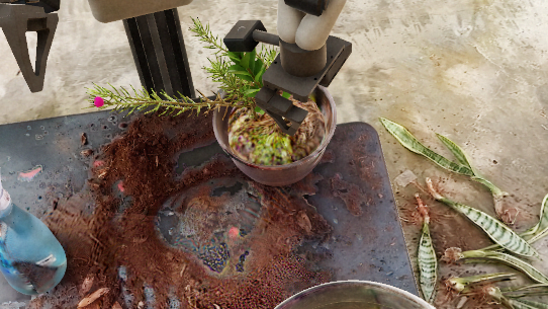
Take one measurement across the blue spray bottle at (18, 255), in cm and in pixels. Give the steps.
Actual size ≈ 8.1 cm
Endpoints: (0, 269), (51, 232)
Size in pixels = sqrt((51 - 0)^2 + (269 - 232)^2) = 63 px
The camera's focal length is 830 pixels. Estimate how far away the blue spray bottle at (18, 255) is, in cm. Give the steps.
Depth = focal length * actual size / size in pixels = 830 * 8.1 / 63 = 106.7 cm
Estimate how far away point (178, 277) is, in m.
1.149
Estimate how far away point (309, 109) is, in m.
1.189
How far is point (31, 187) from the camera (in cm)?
126.6
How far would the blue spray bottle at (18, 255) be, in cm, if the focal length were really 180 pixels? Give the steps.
Depth = focal length * actual size / size in pixels = 180 * 8.1 / 63 = 23.1 cm
